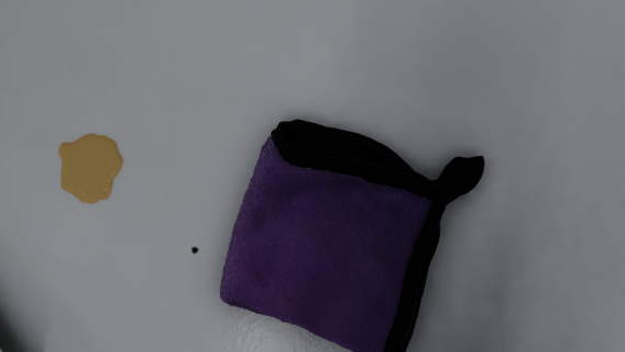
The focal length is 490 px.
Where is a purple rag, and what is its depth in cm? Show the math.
Pixel: (335, 232)
Edges: (307, 330), (378, 142)
Size in pixels = √((378 - 307)² + (330 - 142)²) = 201 px
Real size ≈ 11.3 cm
Depth = focal length × real size / size in pixels = 490 × 11.3 / 201 = 27.5 cm
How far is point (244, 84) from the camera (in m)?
0.286
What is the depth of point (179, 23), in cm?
28.9
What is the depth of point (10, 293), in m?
0.285
